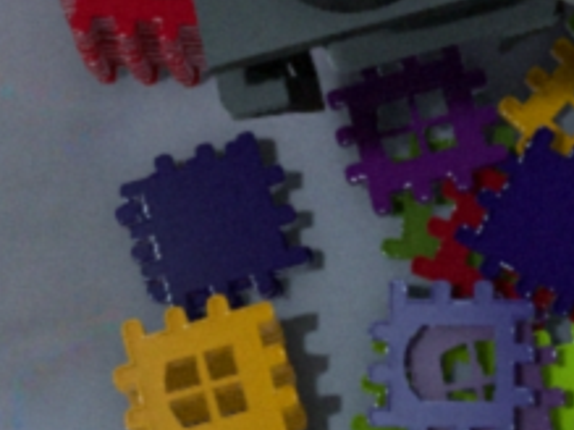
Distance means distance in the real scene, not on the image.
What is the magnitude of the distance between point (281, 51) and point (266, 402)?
135 millimetres

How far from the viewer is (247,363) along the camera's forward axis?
0.817m

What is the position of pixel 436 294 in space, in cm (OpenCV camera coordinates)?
(4.9, 2.6, 83.5)

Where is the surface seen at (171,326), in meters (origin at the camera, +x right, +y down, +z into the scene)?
(-0.037, 0.036, 0.820)

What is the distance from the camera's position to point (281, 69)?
76.0 centimetres

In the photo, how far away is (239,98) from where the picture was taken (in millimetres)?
759

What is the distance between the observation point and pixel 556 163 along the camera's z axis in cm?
84.0

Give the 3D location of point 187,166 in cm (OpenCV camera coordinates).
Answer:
(-3.3, -1.6, 84.9)

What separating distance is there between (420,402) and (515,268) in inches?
2.10

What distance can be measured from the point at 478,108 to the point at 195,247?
4.14 inches

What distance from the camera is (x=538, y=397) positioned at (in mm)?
831

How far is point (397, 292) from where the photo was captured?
0.837 metres

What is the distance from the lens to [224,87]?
2.497 ft

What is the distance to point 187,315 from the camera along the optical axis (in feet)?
2.764

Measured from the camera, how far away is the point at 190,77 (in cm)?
86.1
